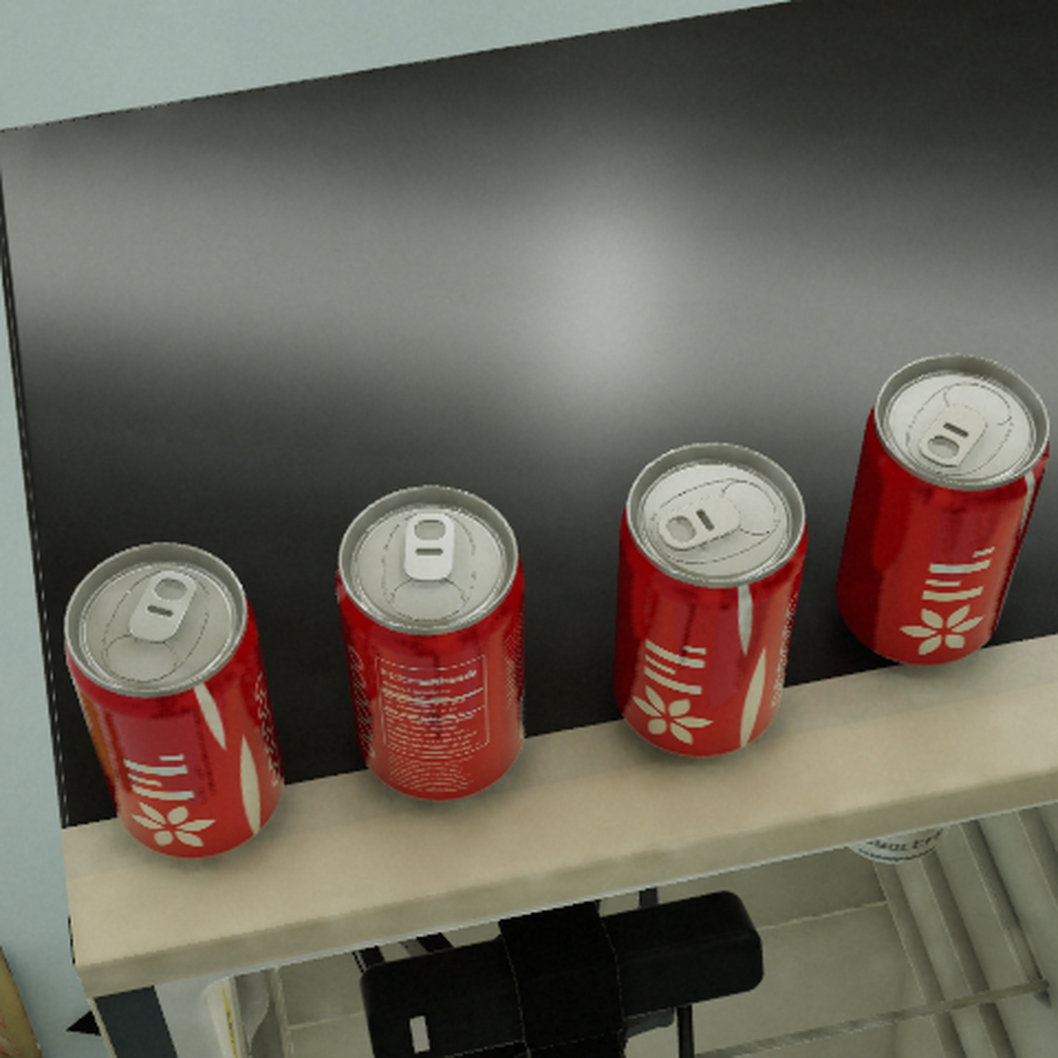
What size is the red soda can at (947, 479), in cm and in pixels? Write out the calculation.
Physical size ≈ 10.7 cm
Endpoints: (901, 663), (978, 357)
Apparent size = √((978 − 901)² + (663 − 357)²) = 316 px
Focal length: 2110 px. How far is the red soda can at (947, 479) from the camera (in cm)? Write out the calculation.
Distance from the camera = focal length × physical size / apparent size = 2110 × 10.7 / 316 = 71.4 cm
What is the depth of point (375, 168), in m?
0.866
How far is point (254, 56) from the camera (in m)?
2.142
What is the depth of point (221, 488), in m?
0.767
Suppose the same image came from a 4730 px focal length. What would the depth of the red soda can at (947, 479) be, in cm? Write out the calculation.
Distance from the camera = focal length × physical size / apparent size = 4730 × 10.7 / 316 = 160.2 cm
